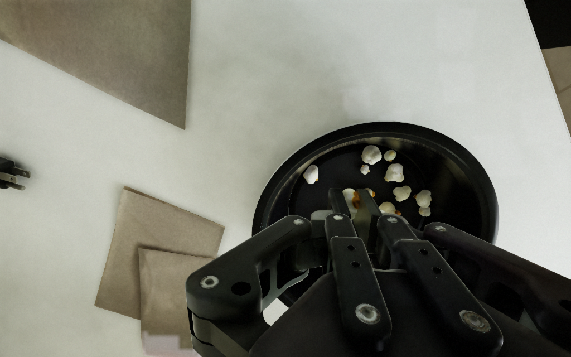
Compute the depth of the brown napkin at pixel column 156, row 215 in camera coordinates.
Answer: I'd say 26 cm.
Are the camera and the point at column 168, row 269 more than 20 cm apart? Write 1 for yes and 0 for no.
Answer: 1
Camera distance of the point at column 483, row 155?
Answer: The point at column 483, row 155 sits about 23 cm away.
The point at column 521, row 32 vs the black power cord at pixel column 6, row 170, which is nearer the lens?
Answer: The point at column 521, row 32 is in front.
distance from camera to the point at column 524, row 56?
Answer: Looks like 20 cm.
How far is the point at column 217, row 244 from where the picture was taken?
Answer: Close to 27 cm.
What distance separates the point at column 68, row 118 from the camera?
Answer: About 24 cm.
